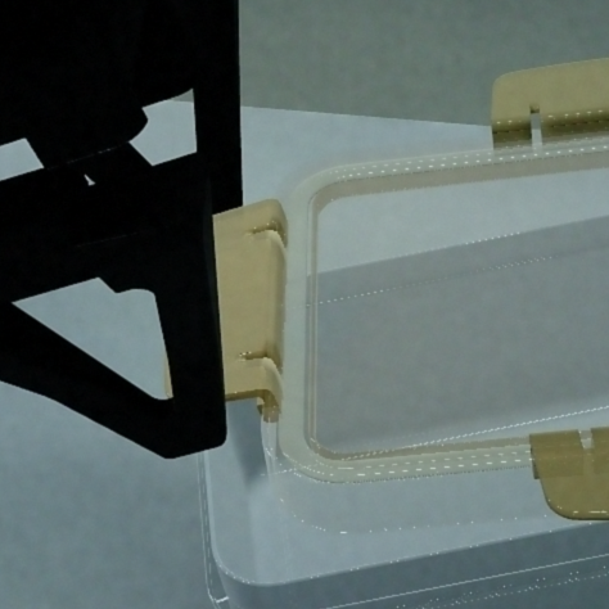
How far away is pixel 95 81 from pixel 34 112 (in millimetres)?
12

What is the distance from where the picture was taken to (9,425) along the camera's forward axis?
521 mm

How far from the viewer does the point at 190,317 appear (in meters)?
0.30

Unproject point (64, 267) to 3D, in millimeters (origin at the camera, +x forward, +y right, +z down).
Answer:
(285, -42, -6)

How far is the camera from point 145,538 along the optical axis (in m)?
0.47

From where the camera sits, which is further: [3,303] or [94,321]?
[94,321]

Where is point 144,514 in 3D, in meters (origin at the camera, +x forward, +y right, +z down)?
(0.482, -0.047, 0.062)

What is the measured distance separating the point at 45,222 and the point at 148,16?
1.77 inches

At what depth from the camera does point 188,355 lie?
317 mm

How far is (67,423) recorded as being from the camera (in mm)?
517

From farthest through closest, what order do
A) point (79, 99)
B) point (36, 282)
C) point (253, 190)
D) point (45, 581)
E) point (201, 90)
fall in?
point (253, 190)
point (45, 581)
point (201, 90)
point (36, 282)
point (79, 99)

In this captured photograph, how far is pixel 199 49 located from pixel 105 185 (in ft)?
0.11

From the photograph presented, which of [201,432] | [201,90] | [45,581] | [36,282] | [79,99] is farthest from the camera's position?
[45,581]

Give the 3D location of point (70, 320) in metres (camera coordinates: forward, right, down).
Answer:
(0.554, -0.080, 0.005)

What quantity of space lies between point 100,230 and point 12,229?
0.050ft

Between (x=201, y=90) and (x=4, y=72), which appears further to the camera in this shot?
(x=201, y=90)

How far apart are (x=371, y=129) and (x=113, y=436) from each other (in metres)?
0.17

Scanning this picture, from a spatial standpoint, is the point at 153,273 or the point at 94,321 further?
the point at 94,321

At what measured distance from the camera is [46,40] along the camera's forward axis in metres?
0.28

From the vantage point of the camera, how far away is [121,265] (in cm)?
28.5

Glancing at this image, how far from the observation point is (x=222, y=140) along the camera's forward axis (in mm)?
373

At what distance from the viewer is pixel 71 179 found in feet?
0.95

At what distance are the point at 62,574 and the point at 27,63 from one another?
228 mm
